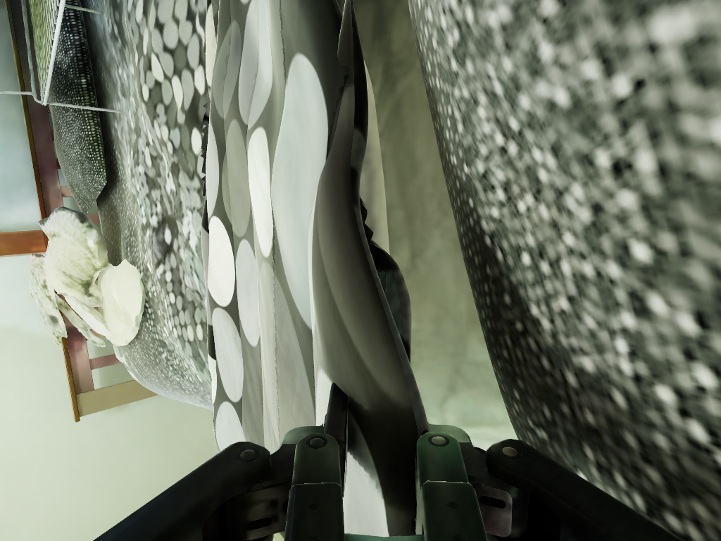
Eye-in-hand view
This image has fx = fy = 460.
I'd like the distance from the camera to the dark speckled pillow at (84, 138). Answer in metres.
1.192 metres

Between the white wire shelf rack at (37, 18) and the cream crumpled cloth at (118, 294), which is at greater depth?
the cream crumpled cloth

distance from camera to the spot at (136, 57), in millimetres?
887 millimetres

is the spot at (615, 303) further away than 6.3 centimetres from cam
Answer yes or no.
yes

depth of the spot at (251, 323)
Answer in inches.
15.5 inches

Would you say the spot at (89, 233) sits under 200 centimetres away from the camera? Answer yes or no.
yes

